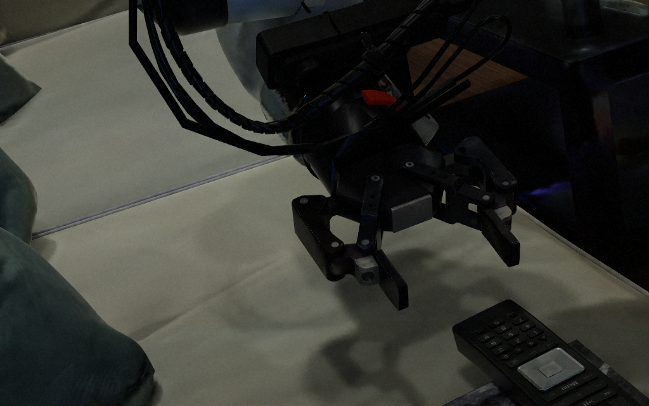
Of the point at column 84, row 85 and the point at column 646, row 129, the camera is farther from the point at column 646, row 129.
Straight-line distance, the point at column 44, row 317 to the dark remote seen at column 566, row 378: thirty-nine centimetres.
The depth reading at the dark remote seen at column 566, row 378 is seventy-seven centimetres.
